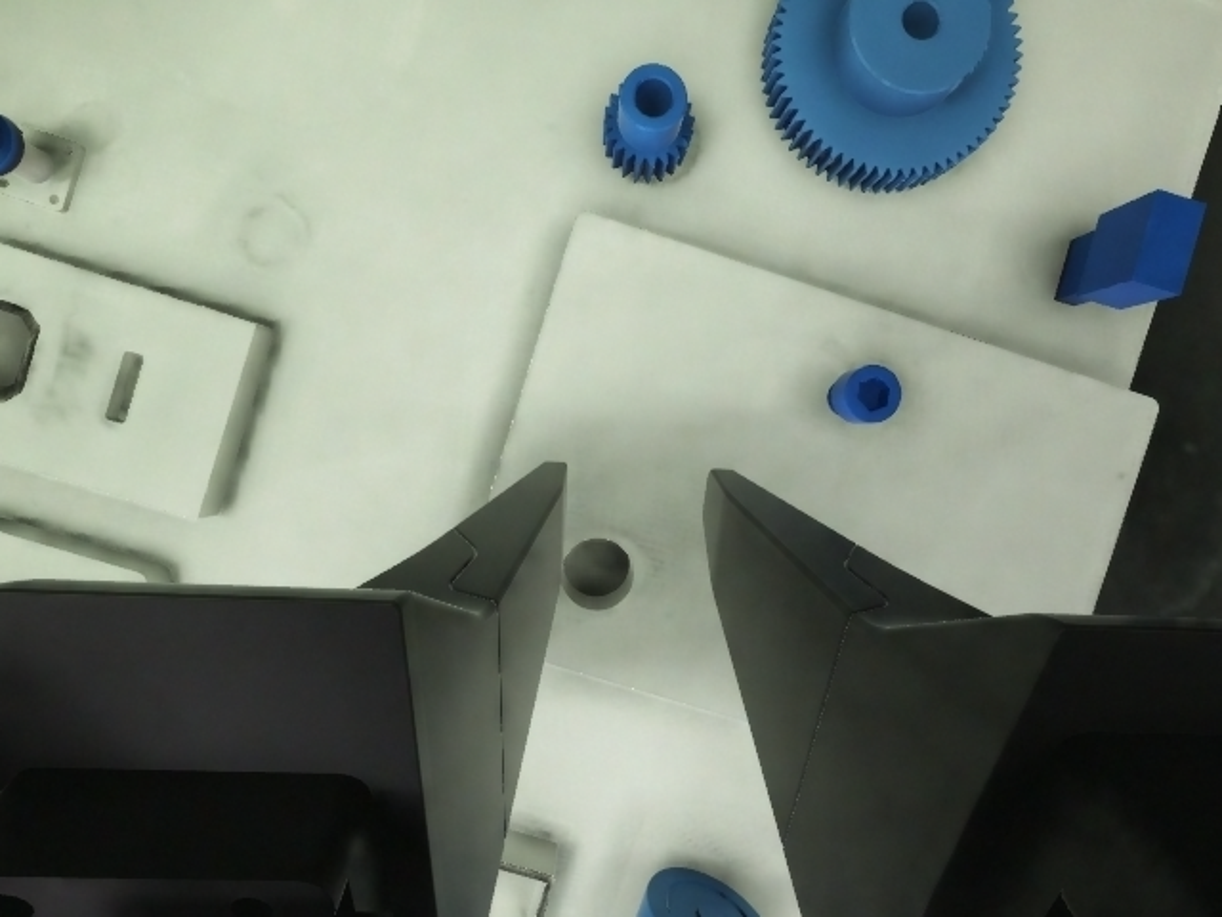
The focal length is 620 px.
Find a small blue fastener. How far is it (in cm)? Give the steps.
Location: (873, 394)
Opposite edges: (863, 366), (863, 423)
Size in pixels = 423 - 366 = 57 px
Physical size ≈ 1.2 cm
Distance = focal length · physical size / size in pixels = 620 · 1.2 / 57 = 13.1 cm
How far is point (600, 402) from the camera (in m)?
0.147
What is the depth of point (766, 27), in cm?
16.0
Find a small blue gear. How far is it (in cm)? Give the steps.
Location: (632, 128)
Opposite edges: (603, 123), (693, 123)
Size in pixels = 693 - 603 = 90 px
Physical size ≈ 2.2 cm
Distance = focal length · physical size / size in pixels = 620 · 2.2 / 90 = 15.2 cm
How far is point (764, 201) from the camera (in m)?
0.161
